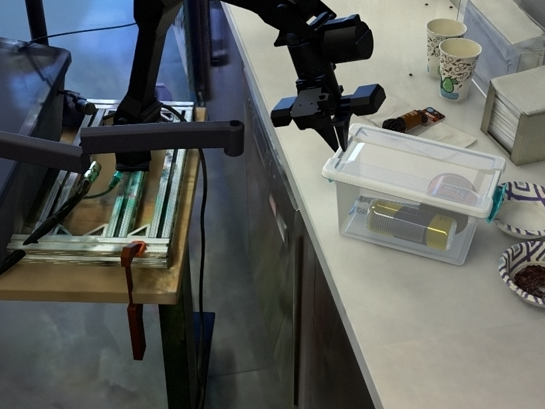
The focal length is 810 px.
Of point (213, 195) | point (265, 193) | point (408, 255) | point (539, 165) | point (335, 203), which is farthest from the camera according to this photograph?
point (213, 195)

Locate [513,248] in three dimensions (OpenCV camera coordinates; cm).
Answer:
(39.0, 7.1, 129.6)

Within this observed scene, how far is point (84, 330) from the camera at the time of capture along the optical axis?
7.805 feet

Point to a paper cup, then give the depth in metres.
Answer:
(465,54), 1.727 metres

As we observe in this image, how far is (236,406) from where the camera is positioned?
2.157 metres

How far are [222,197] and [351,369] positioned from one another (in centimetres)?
159.3

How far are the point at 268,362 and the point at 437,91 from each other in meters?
0.941

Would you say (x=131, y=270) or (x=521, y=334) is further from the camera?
(x=131, y=270)

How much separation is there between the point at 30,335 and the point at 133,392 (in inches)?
15.36

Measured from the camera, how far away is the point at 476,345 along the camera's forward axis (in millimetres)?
1181

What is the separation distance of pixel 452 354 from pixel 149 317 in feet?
4.608

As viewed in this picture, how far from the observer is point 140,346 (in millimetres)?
1440

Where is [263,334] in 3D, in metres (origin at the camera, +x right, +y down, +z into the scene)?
(-0.026, 0.380, 2.363)

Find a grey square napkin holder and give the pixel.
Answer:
(538,144)

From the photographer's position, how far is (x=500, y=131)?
159.2cm

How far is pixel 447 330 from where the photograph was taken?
120.6 centimetres

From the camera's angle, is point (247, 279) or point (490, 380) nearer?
point (490, 380)

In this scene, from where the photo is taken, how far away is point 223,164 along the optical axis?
296.5cm

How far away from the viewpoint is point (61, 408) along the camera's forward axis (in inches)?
84.85
